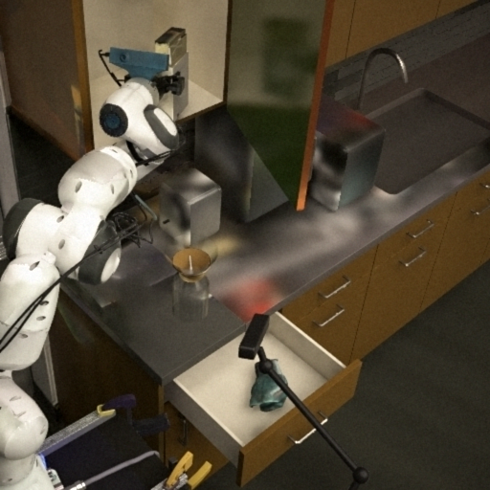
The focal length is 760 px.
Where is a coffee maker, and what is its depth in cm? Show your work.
Position in the image: (189, 303)
Endpoints: (191, 233), (191, 323)
Span in the image = 323 - 233 = 90 px
Actual span ~ 25.6 cm
Depth = focal length * actual span / span in the image = 760 * 25.6 / 90 = 216.2 cm
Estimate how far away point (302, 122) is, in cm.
162.6
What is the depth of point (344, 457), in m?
1.49
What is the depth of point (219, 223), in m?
2.42
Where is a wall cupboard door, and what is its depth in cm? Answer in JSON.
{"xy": [264, 100], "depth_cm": 180.0}
